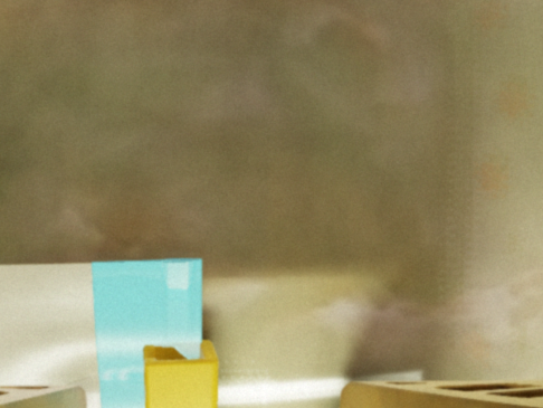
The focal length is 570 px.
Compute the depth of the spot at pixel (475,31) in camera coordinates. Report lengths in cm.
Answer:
The depth is 8.0 cm.
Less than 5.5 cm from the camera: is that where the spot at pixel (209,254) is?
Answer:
no
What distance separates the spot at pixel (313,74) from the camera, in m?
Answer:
It's about 0.077 m away.
